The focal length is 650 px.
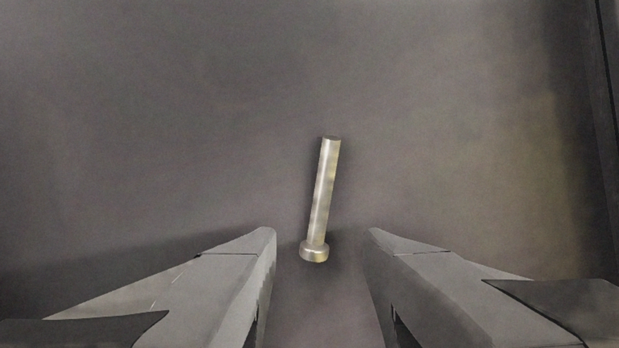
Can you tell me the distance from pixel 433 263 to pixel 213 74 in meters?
0.064

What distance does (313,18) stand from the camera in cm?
13.6

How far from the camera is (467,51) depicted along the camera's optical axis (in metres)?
0.138

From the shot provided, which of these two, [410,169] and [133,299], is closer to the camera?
[133,299]

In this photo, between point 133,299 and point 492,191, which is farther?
point 492,191

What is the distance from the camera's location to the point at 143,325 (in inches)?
2.89

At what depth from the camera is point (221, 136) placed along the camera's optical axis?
0.473 feet

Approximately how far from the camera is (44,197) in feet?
0.489

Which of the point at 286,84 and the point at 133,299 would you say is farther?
the point at 286,84

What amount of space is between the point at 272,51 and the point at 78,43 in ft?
0.135

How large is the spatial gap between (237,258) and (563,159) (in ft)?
0.263

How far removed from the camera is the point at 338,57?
13.8 centimetres

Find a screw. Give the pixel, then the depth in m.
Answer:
[319, 248], 0.147 m

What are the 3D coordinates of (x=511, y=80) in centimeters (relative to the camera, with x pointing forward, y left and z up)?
(14.0, -4.4, 2.0)

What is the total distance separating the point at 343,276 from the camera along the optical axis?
15.6 centimetres

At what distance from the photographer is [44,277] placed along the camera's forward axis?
0.156m

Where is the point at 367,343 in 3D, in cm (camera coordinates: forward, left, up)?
(16.2, -1.5, -4.2)

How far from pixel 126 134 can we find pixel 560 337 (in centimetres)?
10.4
